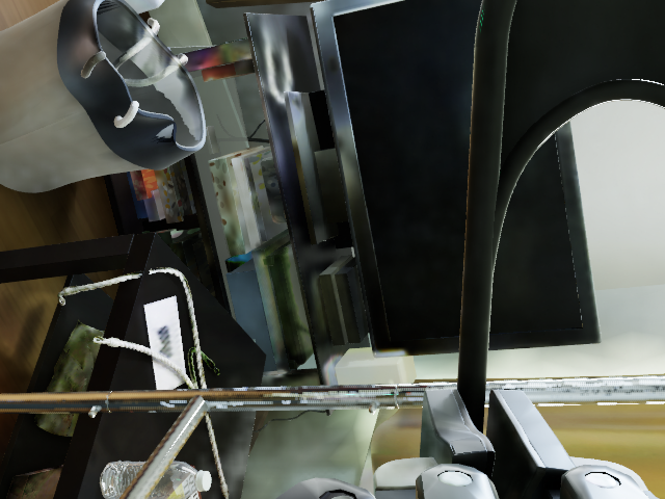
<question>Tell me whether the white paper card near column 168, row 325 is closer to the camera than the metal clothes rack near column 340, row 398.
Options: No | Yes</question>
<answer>No</answer>
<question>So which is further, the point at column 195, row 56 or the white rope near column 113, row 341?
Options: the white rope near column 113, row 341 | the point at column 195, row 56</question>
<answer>the point at column 195, row 56</answer>
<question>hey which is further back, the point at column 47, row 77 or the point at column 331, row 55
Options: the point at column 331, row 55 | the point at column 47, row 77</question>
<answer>the point at column 331, row 55</answer>
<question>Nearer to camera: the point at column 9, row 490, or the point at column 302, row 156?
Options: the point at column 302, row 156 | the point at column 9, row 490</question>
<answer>the point at column 9, row 490</answer>
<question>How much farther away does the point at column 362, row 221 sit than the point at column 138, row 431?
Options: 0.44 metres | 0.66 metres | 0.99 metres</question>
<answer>0.66 metres</answer>
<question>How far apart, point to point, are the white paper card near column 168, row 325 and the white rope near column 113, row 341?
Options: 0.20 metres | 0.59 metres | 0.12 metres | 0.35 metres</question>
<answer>0.20 metres</answer>
